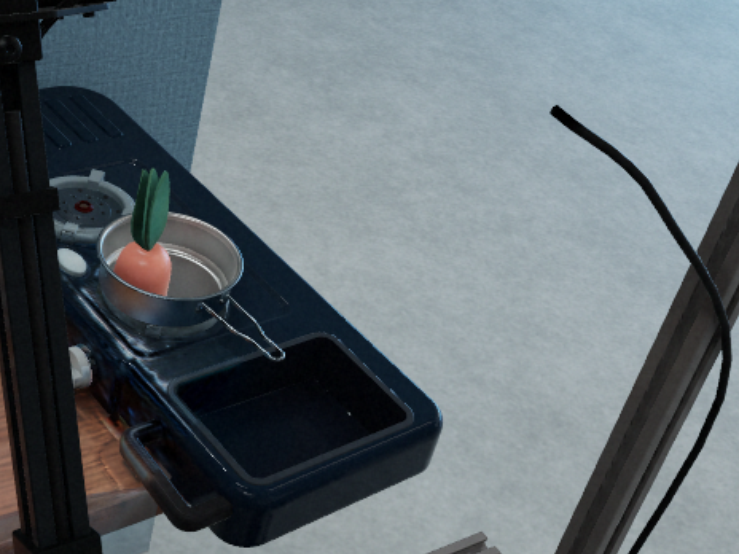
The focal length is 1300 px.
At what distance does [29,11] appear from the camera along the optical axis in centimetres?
42.4

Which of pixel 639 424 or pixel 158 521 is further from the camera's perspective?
pixel 158 521

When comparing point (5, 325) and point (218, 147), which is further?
point (218, 147)

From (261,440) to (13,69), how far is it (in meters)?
0.458

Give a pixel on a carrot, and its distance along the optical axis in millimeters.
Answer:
(147,225), 833 millimeters

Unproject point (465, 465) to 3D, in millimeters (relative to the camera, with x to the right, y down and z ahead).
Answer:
(143, 279, 1934)

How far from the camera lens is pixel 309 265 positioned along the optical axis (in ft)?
7.392

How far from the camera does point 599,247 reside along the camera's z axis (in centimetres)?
253.0

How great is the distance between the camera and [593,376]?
2.188 metres

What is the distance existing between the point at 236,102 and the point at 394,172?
1.185ft

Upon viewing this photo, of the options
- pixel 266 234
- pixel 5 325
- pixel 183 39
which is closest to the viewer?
pixel 5 325

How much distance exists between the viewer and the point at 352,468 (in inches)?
31.82

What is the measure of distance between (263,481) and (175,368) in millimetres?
109

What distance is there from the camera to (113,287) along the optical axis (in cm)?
84.3

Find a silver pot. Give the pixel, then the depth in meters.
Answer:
[191, 293], 0.885 meters

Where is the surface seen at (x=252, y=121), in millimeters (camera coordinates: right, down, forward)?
(-234, -311, 2606)

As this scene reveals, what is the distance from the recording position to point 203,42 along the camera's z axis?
3.842ft

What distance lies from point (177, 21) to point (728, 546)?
1222 millimetres

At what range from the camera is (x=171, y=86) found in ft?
3.866
